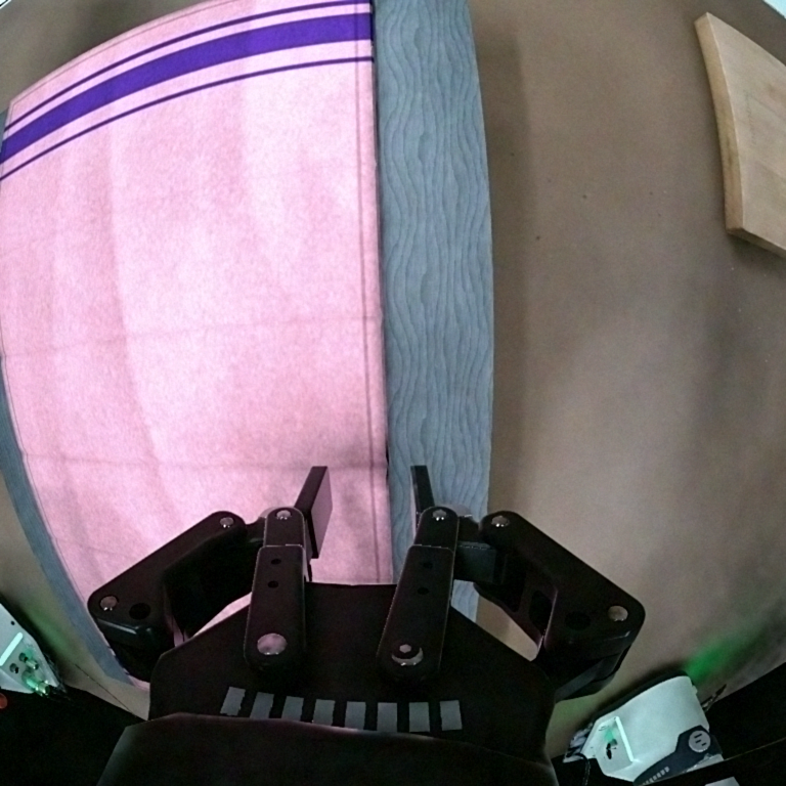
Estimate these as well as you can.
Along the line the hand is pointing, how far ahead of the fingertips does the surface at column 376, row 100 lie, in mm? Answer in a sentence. Along the tool axis, the surface at column 376, row 100 sits beyond the tool tip by 20 millimetres.
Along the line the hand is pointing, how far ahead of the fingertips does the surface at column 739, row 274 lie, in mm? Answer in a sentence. Along the tool axis, the surface at column 739, row 274 sits beyond the tool tip by 107 millimetres.
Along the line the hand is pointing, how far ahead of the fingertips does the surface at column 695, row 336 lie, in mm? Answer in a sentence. Along the tool axis, the surface at column 695, row 336 sits beyond the tool tip by 107 millimetres.
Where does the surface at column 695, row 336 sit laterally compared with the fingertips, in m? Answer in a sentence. Centering the tool tip on the surface at column 695, row 336 calls for a sideways translation of 0.259 metres to the right.
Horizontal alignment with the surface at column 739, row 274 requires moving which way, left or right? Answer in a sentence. To center on the surface at column 739, row 274, the arm must translate right.
